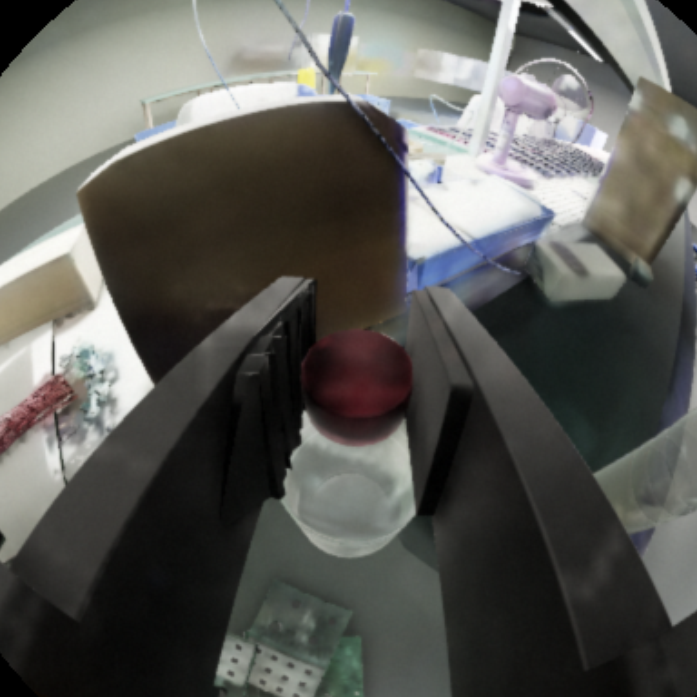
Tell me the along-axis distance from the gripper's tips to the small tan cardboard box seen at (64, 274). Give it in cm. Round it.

Approximately 18 centimetres.

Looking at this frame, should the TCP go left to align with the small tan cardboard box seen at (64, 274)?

Yes

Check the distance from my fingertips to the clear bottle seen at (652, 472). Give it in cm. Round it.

20 centimetres, roughly.

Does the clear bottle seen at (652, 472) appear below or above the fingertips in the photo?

In the photo, the clear bottle seen at (652, 472) is below the fingertips.

